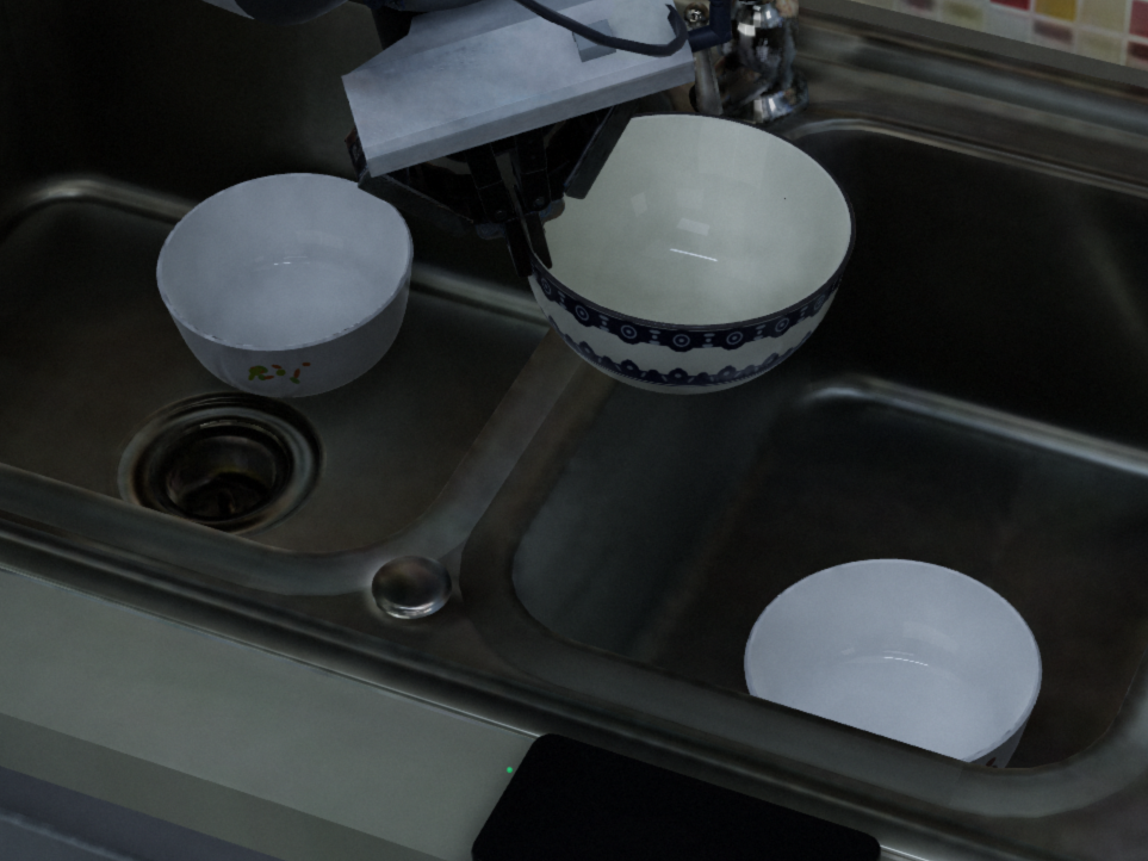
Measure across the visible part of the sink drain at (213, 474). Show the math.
True size ≈ 7.6 cm
Opposite edges: (151, 474), (288, 474)
Size in pixels = 288 - 151 = 137 px
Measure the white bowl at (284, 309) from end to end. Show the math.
True size ≈ 14.4 cm
Opposite edges: (156, 268), (407, 298)
Size in pixels = sqrt((407 - 156)^2 + (298 - 268)^2) = 253 px
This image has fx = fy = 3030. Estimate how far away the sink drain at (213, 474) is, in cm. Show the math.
Depth = focal length * true size / size in pixels = 3030 * 7.6 / 137 = 168.1 cm
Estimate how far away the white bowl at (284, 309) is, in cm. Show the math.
Depth = focal length * true size / size in pixels = 3030 * 14.4 / 253 = 172.5 cm
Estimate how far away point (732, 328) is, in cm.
131.7
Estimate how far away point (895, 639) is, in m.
1.54
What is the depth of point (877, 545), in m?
1.60
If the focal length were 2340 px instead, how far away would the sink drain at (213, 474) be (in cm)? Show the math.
Depth = focal length * true size / size in pixels = 2340 * 7.6 / 137 = 129.8 cm
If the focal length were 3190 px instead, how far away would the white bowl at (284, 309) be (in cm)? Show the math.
Depth = focal length * true size / size in pixels = 3190 * 14.4 / 253 = 181.6 cm
